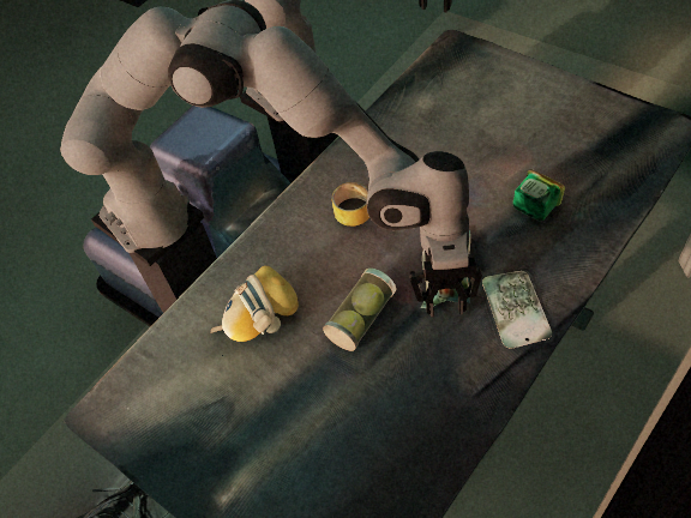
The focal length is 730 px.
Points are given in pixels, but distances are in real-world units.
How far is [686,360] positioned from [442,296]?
79.0 cm

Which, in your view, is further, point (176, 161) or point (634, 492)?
point (176, 161)

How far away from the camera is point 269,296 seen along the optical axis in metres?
1.409

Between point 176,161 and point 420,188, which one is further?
point 176,161

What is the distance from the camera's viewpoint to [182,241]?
1.650m

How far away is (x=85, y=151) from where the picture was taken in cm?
130.2

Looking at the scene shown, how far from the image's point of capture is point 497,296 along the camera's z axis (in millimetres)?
1478

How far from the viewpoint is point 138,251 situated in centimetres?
161.6

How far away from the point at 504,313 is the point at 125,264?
112.9 cm

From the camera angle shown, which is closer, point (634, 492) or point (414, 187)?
point (634, 492)

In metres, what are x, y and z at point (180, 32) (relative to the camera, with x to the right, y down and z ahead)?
(-0.267, -0.366, 1.178)

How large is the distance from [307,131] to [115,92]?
354 mm

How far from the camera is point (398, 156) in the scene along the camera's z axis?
4.391ft

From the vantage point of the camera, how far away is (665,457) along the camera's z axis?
30.54 inches

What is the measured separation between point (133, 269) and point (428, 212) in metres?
1.088

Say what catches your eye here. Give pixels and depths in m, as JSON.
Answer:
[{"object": "green box", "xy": [545, 199], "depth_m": 1.533}, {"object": "flat rectangular pack", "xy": [517, 296], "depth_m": 1.473}, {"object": "yellow tape roll", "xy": [342, 193], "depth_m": 1.648}, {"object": "clear tube", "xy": [372, 299], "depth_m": 1.427}]

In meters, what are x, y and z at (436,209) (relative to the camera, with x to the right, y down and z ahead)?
(0.156, -0.086, 1.267)

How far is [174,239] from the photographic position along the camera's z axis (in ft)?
5.328
